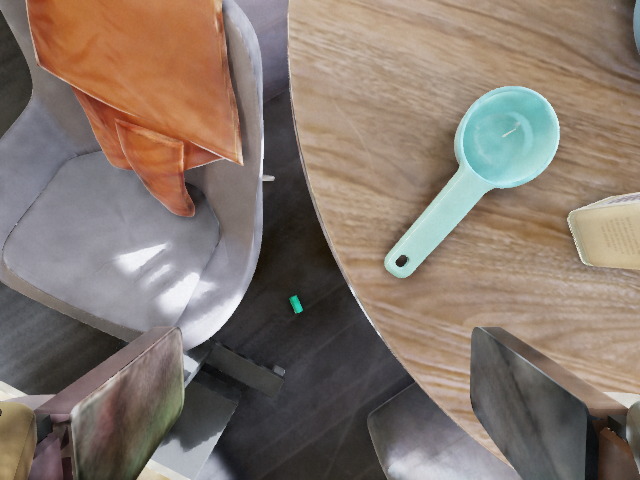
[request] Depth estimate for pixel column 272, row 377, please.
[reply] It's roughly 1.161 meters from the lens.
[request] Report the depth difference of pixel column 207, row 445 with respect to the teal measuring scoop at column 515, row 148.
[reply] It's 0.801 meters deeper.
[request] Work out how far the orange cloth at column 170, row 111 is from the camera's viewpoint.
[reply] About 0.632 meters.
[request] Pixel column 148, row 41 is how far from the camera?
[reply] That's 0.538 meters.
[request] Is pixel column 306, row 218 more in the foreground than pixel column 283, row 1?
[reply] No.
